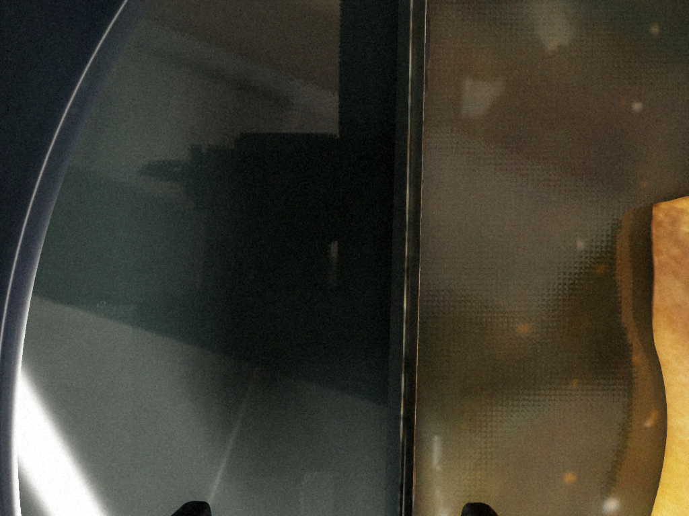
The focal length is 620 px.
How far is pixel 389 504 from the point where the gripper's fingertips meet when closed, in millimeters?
16

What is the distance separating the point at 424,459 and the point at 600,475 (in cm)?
3.6

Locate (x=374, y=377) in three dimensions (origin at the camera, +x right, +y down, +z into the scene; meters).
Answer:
(0.006, 0.024, 0.123)

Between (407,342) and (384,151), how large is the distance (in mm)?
51

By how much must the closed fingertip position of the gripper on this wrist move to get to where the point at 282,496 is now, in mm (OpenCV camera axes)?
(-11, 7, 32)

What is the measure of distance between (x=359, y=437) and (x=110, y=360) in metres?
0.051

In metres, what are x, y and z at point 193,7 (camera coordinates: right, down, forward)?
(-0.027, -0.045, 0.112)

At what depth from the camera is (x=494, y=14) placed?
0.111 meters

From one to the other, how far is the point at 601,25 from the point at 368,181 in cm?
5.1

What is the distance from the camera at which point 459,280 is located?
0.379ft

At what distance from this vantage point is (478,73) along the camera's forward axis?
11.2 cm

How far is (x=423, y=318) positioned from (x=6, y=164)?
0.256ft

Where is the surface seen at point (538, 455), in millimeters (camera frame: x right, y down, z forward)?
(38, 39, 121)

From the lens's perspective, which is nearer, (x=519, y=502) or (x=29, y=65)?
(x=29, y=65)

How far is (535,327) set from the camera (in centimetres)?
11.8

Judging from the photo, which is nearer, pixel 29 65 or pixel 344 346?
pixel 29 65

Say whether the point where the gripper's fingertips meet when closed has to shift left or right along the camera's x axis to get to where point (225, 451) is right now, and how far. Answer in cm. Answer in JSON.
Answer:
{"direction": "left", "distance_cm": 2.2}

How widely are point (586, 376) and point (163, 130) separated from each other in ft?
0.306

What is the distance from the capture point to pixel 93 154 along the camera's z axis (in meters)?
0.113

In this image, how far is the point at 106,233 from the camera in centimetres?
11.4

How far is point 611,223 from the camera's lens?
0.118m

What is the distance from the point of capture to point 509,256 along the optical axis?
0.381 ft

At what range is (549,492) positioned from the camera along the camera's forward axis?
4.81 inches
